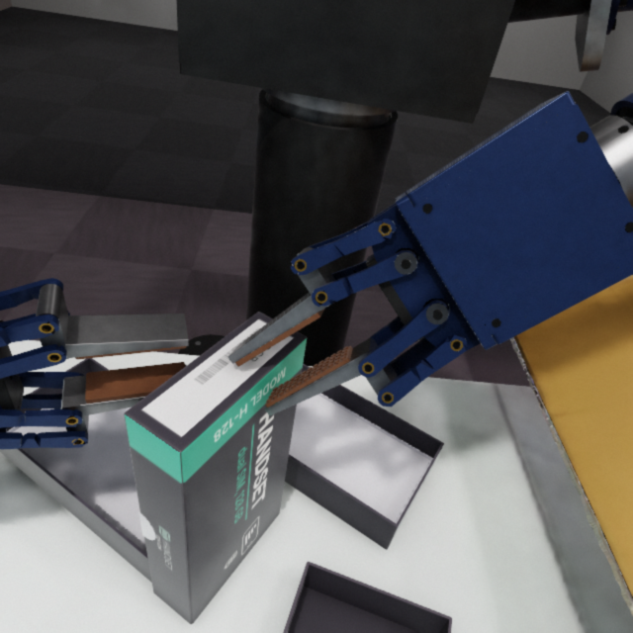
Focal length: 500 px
depth of the spot at <205, 458>
Tell me briefly.
Measured from the camera, the spot at <205, 458> is 25.3 centimeters away.
depth of the spot at <345, 579>
Tell me briefly.
Measured from the camera, the spot at <345, 579> is 35.5 centimeters away.
depth of the spot at <256, 67>
Tell me briefly.
Measured from the camera, the spot at <256, 67> is 47.2 centimeters away.
